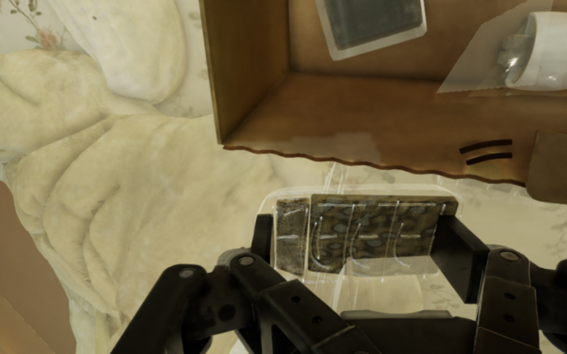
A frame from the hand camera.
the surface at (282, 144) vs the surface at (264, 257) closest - the surface at (264, 257)
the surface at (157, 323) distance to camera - 0.09 metres
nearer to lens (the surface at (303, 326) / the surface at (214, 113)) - the surface at (303, 326)
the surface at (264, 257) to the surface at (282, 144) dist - 0.05 metres
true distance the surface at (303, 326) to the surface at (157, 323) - 0.04 metres
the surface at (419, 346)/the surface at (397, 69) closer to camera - the surface at (419, 346)
